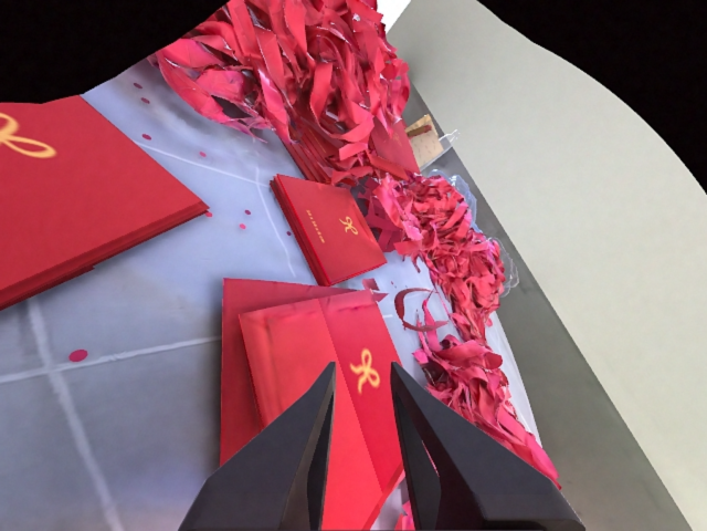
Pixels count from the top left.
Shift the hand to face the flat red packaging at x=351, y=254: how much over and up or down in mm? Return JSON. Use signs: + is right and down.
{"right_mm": -8, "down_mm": -26}
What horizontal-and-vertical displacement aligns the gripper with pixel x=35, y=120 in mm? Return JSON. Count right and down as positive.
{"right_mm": -185, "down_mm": -135}
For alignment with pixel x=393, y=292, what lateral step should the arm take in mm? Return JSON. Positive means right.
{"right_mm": 61}
